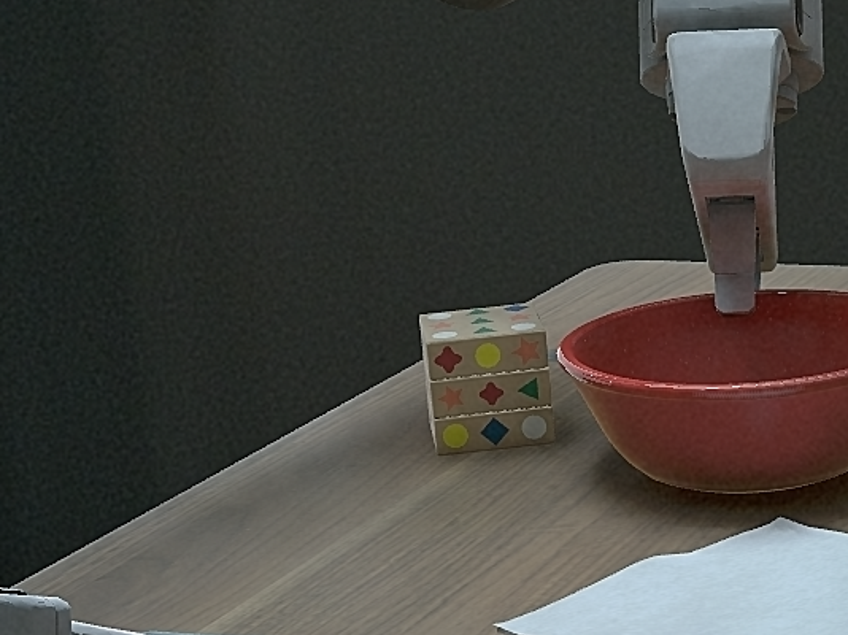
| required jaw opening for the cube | 5.8 cm |
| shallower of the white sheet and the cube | The white sheet |
